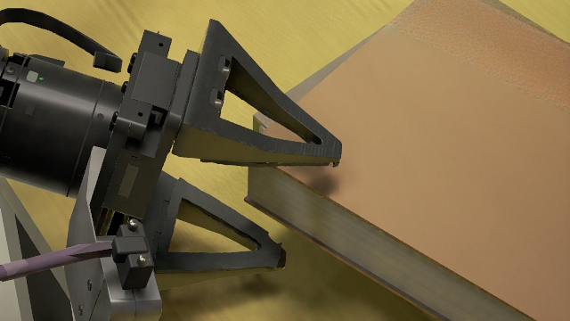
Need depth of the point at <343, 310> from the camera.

672mm

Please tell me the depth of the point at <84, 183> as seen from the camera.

593mm

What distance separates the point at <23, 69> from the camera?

605mm

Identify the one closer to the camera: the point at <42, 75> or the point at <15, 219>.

the point at <42, 75>

